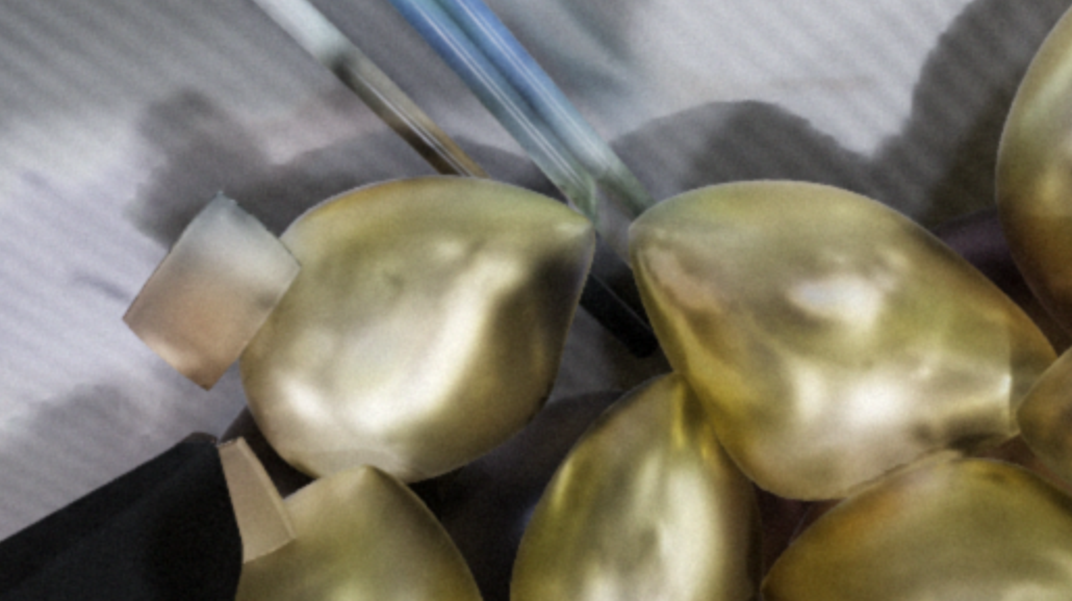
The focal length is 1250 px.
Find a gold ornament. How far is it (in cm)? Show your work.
Position in the image: (429, 306)
Edge pixels: (125, 315), (567, 336)
Apparent span = √((567 − 125)² + (336 − 315)²) = 442 px
Actual span ≈ 8.4 cm
Depth = focal length × actual span / apparent span = 1250 × 8.4 / 442 = 23.8 cm
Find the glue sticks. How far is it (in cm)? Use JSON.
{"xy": [496, 44], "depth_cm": 25.5}
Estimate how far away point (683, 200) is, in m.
0.246
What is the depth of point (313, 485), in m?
0.231
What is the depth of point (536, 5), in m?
0.260
